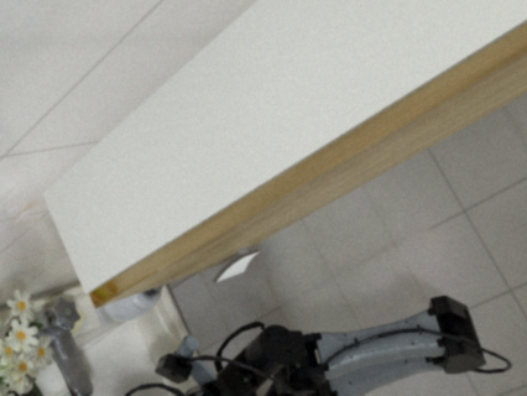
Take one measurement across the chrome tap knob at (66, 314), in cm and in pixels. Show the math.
True span: about 4.8 cm
Endpoints: (49, 308), (79, 319)
Apparent span = sqrt((79 - 49)^2 + (319 - 308)^2) = 32 px
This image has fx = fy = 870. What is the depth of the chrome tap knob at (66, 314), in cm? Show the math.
Depth = focal length * true span / apparent span = 870 * 4.8 / 32 = 130.5 cm
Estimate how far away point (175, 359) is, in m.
1.25
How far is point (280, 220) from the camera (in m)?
0.83
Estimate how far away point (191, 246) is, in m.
0.75
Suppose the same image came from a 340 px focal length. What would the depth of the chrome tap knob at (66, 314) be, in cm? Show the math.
Depth = focal length * true span / apparent span = 340 * 4.8 / 32 = 51.0 cm
